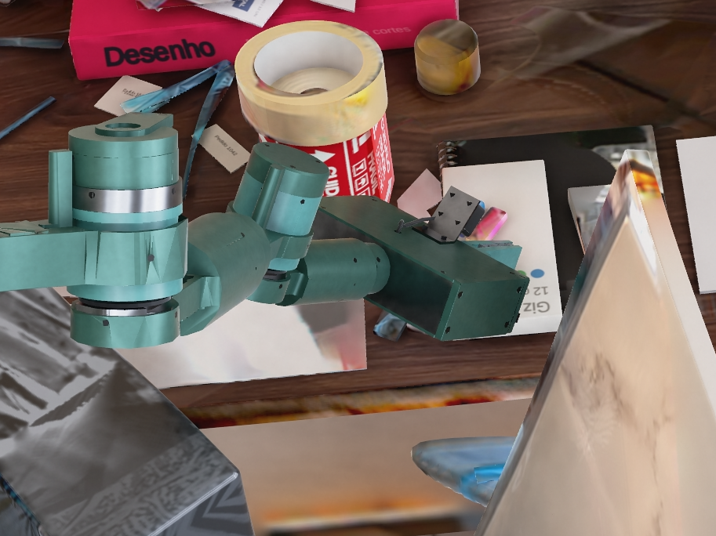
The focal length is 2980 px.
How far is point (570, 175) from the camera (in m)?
2.32
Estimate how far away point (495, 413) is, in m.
3.10
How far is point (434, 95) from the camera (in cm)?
243.8
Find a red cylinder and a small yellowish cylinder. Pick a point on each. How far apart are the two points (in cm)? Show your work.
Red cylinder: at (381, 125), depth ≈ 230.1 cm
Small yellowish cylinder: at (446, 67), depth ≈ 241.4 cm
Gap across the image ≈ 7.8 cm
Depth gap = 241.4 − 230.1 = 11.3 cm
Straight-line distance = √(gap across the image² + depth gap²) = √(7.8² + 11.3²) = 13.7 cm
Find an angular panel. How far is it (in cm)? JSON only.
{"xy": [601, 463], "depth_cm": 201.0}
